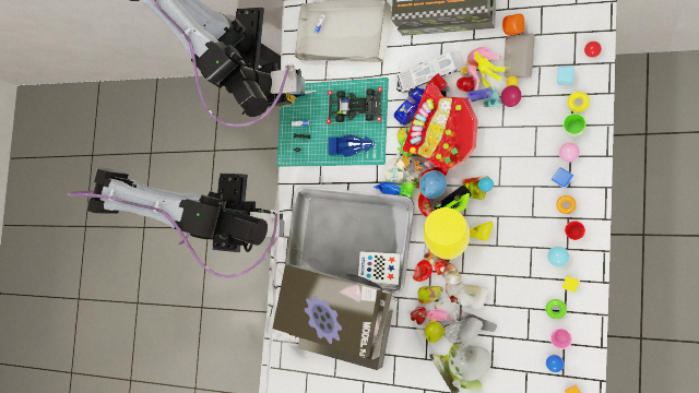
From where this photo was taken, how far away is the spot at (496, 70)?
1) 4.7 feet
2) 11.9 feet
3) 19.0 feet
4) 7.5 feet
1

In the actual world, the open grey cardboard box @ (353, 22) is how far from the red toy piano @ (441, 126)?
1) 2.1 feet
2) 1.3 feet
2

Looking at this photo, would you say the toy carton @ (320, 320) is nearer to the camera than the green cutting mat @ (309, 155)?
1) No
2) Yes
2

From where this photo was taken, how far away is the spot at (322, 105)?
1) 1.4 feet
2) 5.2 feet
3) 2.2 feet
4) 3.4 feet
2

what depth is the open grey cardboard box @ (353, 22) at
1) 5.2 feet
2) 3.1 feet
1

